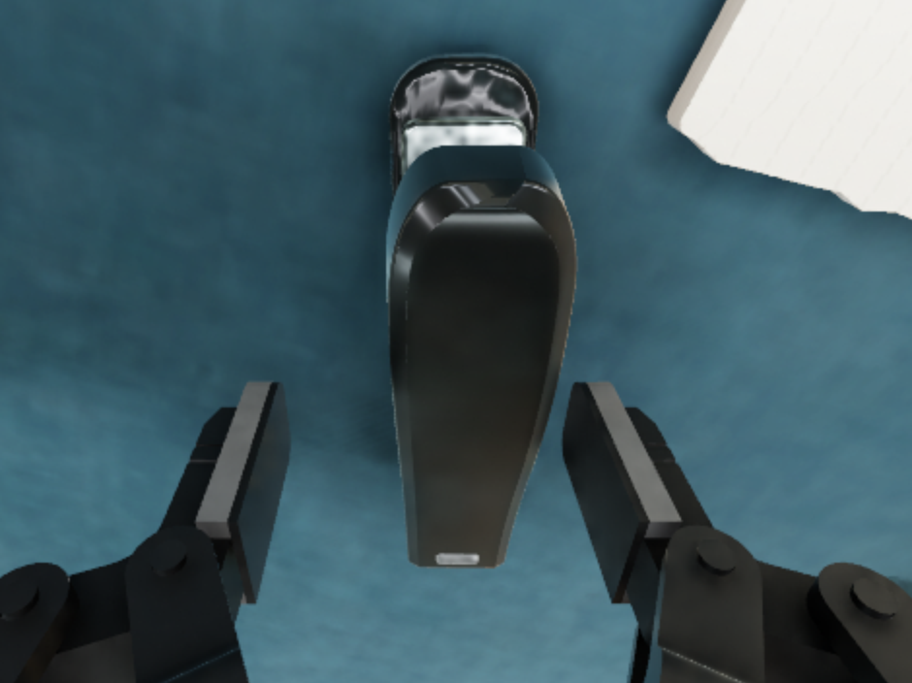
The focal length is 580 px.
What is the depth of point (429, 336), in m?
0.089
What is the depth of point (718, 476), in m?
0.181
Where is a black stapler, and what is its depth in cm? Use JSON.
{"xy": [480, 130], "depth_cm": 11.9}
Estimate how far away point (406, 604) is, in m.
0.222
